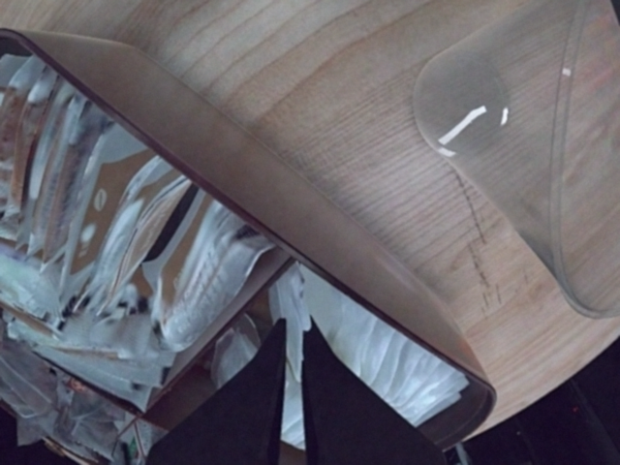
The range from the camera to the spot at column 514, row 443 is 1169mm.
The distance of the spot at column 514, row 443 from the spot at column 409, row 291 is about 1961mm.
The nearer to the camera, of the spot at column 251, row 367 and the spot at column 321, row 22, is the spot at column 251, row 367.
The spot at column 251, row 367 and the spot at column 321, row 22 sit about 115mm from each other.
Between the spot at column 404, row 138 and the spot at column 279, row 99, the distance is 51mm.
